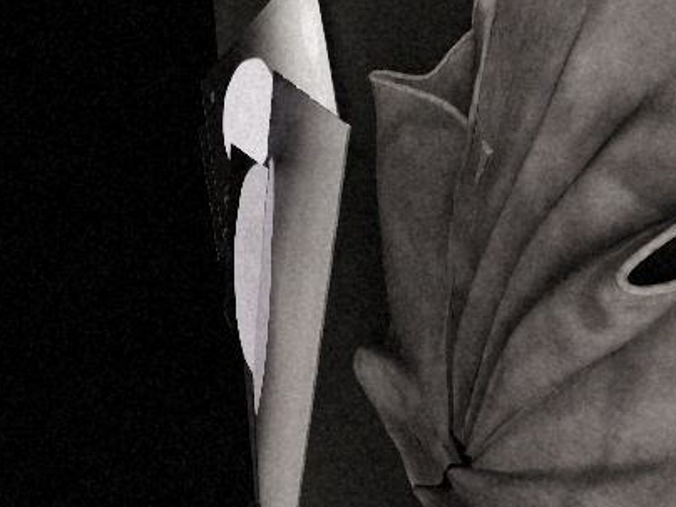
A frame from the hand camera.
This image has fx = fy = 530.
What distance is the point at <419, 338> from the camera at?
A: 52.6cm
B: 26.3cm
B
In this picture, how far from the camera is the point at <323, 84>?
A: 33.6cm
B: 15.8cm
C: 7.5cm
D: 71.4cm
A
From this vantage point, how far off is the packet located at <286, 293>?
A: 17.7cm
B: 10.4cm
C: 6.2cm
B
